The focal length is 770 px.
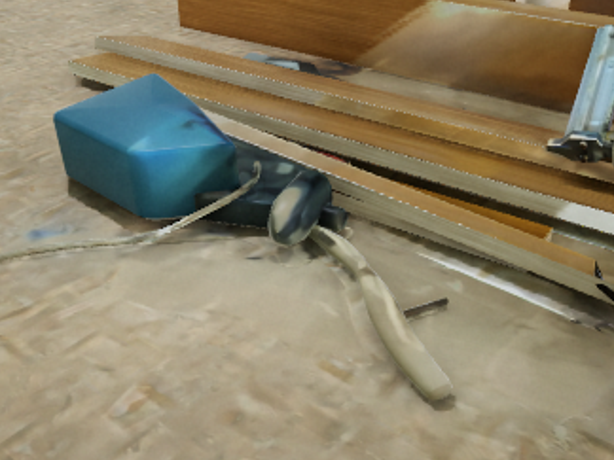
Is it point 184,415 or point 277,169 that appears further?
point 277,169

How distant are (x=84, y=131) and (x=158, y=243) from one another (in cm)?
15.5

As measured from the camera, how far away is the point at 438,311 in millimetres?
660

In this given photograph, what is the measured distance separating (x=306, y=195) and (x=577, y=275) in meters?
0.254

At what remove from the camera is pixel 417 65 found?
3.626 feet

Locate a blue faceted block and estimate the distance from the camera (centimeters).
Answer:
(118, 150), 77.4 centimeters

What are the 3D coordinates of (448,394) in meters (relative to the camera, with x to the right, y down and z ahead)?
(0.104, 0.122, 0.576)

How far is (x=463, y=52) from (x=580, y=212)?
0.387 meters

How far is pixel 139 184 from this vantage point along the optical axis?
778 millimetres

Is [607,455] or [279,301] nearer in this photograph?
[607,455]

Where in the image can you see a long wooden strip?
(459, 230)

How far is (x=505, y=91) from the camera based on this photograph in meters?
1.036

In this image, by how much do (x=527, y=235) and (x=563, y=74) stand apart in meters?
0.368

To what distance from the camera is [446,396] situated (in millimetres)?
574

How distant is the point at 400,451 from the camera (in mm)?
532

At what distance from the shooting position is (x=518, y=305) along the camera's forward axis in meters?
0.663

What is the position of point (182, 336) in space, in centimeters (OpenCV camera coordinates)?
(-10.4, 8.9, 64.4)

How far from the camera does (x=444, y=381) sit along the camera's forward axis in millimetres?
567

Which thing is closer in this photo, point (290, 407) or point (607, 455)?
point (607, 455)
